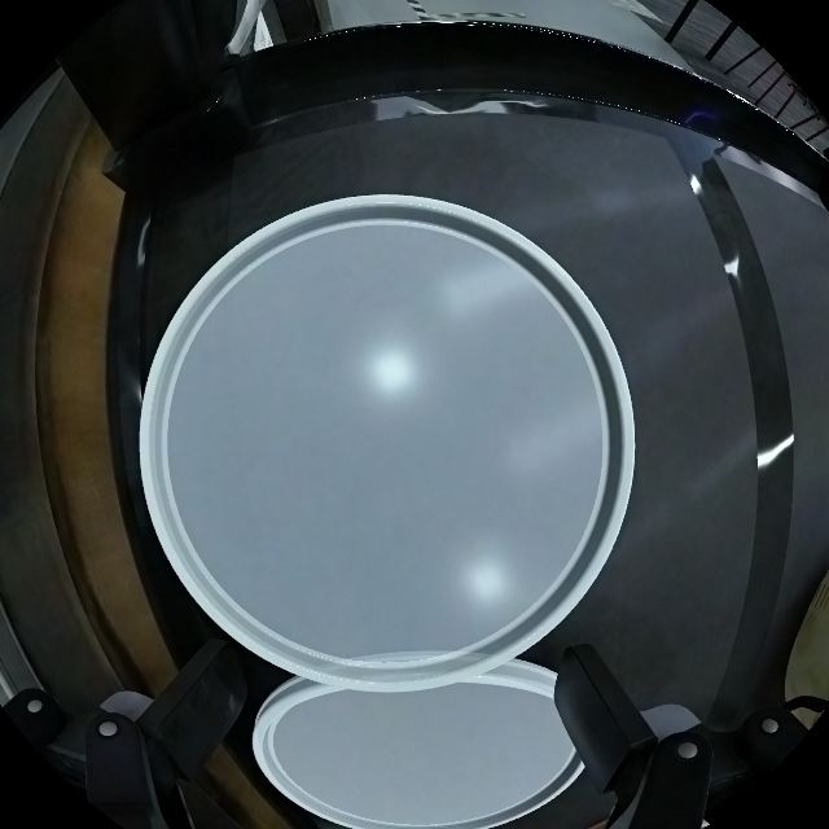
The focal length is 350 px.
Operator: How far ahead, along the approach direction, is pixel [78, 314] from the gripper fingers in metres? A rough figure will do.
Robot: about 0.05 meters
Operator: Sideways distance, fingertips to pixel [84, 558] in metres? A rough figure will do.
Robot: left: 0.16 meters
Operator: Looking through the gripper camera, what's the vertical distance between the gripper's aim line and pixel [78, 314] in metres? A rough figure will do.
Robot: up: 0.13 meters
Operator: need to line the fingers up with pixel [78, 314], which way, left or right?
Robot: left
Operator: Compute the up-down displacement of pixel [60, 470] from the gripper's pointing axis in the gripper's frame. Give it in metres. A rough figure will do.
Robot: up: 0.04 meters
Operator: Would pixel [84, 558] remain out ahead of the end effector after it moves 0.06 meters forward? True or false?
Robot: false
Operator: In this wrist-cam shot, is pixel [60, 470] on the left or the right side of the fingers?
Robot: left
